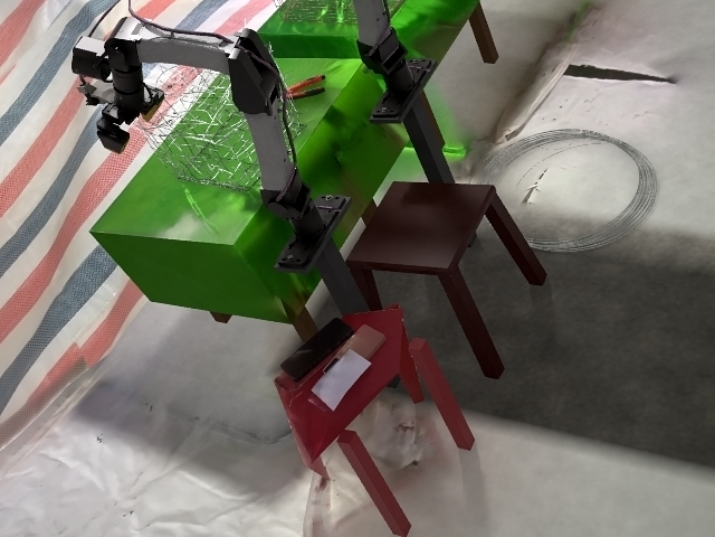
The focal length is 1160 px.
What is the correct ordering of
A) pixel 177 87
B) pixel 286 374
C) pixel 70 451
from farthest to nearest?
pixel 177 87, pixel 70 451, pixel 286 374

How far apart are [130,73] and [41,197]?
81.5cm

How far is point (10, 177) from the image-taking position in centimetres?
275.8

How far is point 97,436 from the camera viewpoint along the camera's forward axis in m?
2.764

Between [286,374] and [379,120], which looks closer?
[286,374]

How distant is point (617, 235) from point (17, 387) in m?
1.481

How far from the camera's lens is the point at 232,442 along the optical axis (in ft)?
8.702

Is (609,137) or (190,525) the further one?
(609,137)

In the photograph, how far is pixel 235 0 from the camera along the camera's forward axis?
11.371 ft

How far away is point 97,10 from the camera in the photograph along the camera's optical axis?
3151mm

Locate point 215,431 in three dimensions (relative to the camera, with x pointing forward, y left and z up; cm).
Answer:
(268.8, 33.1, -37.7)

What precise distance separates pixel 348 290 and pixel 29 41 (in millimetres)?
1122

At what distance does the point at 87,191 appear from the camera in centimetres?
301.0

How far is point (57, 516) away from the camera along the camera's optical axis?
2.624 m

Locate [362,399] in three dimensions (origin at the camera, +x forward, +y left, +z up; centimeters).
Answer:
(218.7, -0.9, -24.8)

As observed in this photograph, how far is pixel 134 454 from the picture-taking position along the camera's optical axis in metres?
2.696

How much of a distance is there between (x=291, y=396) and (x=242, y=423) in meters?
0.452
